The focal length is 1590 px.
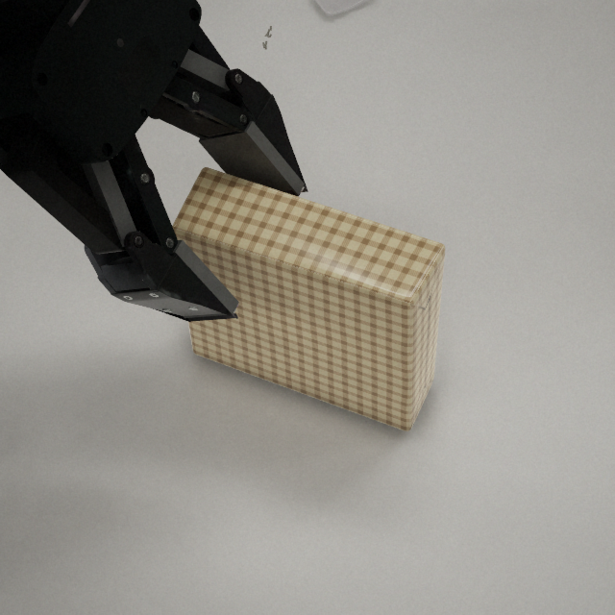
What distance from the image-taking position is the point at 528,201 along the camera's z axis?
0.740m

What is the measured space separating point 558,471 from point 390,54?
243 millimetres

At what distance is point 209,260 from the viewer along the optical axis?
24.56 inches

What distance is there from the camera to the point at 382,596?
635 mm

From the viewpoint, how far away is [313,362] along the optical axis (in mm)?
657

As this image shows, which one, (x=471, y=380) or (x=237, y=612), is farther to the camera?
(x=471, y=380)

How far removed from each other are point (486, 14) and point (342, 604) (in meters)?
0.327

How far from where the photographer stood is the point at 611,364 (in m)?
0.690

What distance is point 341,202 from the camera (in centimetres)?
74.4

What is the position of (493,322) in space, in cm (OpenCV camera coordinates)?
(8.3, 0.7, 70.5)

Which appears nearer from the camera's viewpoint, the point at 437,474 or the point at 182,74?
the point at 182,74

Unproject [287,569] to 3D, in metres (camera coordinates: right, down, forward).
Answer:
(-0.008, 0.106, 0.643)

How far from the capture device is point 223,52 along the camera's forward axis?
0.798 meters

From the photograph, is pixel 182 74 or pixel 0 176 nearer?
pixel 182 74

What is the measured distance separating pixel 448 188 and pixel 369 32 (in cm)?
10.6

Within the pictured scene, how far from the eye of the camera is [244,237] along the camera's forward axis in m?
0.609

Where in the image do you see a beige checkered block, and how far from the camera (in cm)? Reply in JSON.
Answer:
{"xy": [313, 331], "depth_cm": 63.5}

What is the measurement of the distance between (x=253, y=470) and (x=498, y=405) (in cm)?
10.9
